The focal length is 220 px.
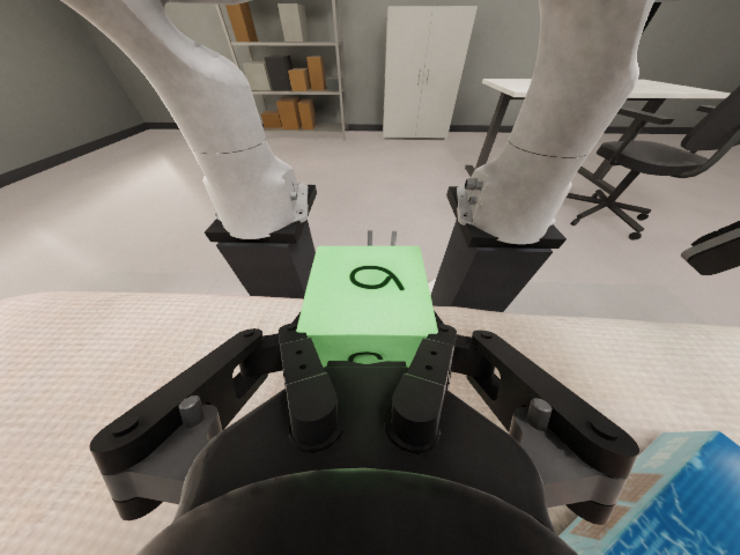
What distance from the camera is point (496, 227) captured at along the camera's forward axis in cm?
39.2

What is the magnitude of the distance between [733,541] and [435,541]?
0.296m

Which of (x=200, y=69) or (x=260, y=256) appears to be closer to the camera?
(x=200, y=69)

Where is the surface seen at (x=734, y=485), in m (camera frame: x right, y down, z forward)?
(0.265, 0.151, 0.157)

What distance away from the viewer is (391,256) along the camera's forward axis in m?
0.141

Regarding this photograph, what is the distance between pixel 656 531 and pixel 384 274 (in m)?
0.247

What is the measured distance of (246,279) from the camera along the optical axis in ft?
1.604

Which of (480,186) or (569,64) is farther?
(480,186)

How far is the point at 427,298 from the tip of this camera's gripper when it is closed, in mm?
49

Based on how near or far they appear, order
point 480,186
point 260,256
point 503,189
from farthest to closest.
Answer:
point 260,256 > point 480,186 > point 503,189

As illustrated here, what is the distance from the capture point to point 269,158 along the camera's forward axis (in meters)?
0.365

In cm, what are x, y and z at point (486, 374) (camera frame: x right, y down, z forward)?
(5.4, 4.5, 10.0)

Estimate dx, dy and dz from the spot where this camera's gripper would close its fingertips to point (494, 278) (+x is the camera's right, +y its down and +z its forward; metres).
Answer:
(0.266, -0.025, 0.309)

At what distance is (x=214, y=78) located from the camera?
26.0cm

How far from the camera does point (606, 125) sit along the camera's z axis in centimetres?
27.8

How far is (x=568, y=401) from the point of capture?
0.215 feet

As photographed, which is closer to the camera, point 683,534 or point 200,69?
point 683,534

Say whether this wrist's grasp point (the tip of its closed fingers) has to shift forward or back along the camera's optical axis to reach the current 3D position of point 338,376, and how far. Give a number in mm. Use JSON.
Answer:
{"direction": "back", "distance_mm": 75}

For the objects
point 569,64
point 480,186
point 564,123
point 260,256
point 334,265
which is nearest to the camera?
point 334,265

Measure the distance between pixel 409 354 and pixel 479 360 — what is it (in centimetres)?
3.4

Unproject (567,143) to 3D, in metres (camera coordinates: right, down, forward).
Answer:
(0.262, -0.177, 0.287)

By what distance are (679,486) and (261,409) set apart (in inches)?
11.59

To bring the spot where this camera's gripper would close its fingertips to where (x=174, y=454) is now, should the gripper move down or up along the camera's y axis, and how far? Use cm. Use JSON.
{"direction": "down", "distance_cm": 2.1}

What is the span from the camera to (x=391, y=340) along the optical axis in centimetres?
10.7

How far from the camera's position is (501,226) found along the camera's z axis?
38.6cm

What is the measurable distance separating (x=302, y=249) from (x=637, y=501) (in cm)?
53.9

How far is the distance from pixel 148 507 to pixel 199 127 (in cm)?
38.2
